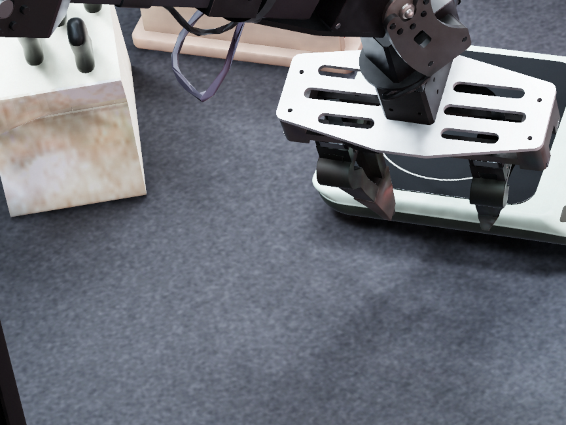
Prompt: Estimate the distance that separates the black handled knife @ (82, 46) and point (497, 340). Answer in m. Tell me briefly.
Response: It comes to 0.29m.

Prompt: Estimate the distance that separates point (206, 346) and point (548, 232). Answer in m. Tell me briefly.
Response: It comes to 0.21m.

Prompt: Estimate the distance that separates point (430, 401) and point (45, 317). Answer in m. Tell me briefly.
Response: It comes to 0.24m.

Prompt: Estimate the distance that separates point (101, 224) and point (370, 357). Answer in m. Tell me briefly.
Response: It comes to 0.21m.

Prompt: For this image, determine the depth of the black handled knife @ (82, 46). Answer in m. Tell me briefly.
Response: It's roughly 1.75m from the lens.

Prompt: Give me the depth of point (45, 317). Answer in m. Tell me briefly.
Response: Roughly 1.82m from the viewpoint.

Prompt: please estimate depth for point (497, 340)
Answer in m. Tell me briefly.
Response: Its depth is about 1.76m.

